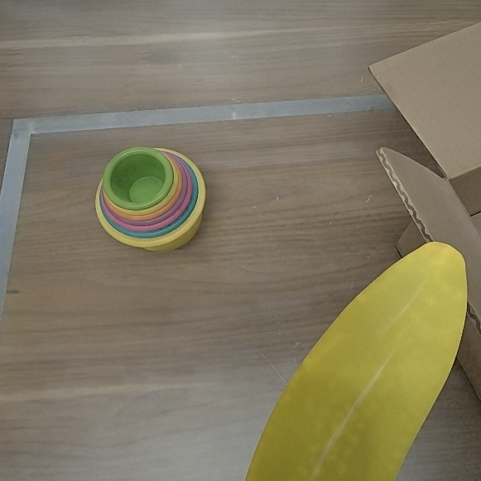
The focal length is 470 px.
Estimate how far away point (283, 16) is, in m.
0.51
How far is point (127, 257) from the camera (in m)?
0.40
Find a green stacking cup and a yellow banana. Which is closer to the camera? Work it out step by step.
Green stacking cup: at (132, 180), depth ≈ 36.9 cm
Yellow banana: at (411, 329), depth ≈ 12.5 cm
Comparison: 12.5 < 36.9
Answer: yellow banana
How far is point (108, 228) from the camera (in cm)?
35.9
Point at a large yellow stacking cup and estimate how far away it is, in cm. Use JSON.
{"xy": [192, 222], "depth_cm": 36.4}
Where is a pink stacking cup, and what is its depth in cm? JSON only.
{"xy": [148, 228], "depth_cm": 34.9}
